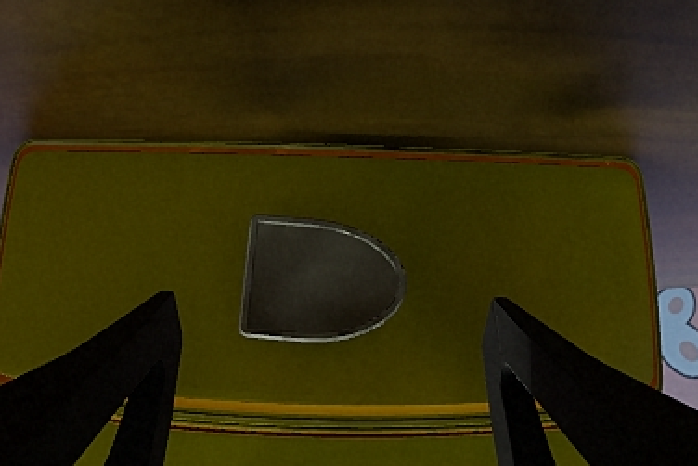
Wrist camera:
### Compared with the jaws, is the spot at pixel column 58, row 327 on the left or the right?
Left for the spot at pixel column 58, row 327.

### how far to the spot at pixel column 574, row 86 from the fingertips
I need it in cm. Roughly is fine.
About 7cm from the spot at pixel column 574, row 86.

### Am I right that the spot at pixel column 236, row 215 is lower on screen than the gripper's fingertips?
No.

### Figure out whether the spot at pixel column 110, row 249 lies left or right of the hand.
Left, judging by the image.

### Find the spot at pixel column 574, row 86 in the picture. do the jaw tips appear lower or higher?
In the picture, the jaw tips appear lower than the spot at pixel column 574, row 86.

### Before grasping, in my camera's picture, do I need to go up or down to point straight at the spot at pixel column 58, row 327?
I'd say down.

